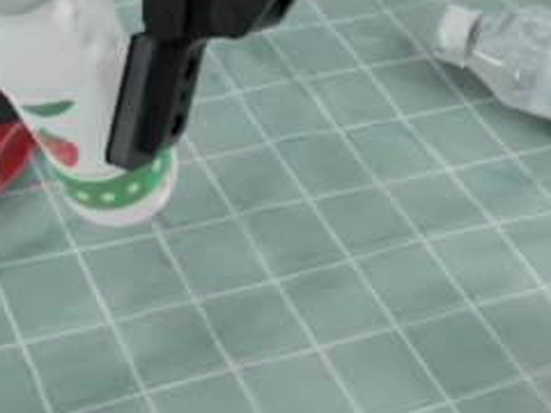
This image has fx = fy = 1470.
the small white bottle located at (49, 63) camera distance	36.3 centimeters
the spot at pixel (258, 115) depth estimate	77.0 centimeters
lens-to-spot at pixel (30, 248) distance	67.5 centimeters
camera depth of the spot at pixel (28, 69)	36.4 centimeters
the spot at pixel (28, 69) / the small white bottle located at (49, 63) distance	0.6 centimeters
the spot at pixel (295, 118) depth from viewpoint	77.1 centimeters
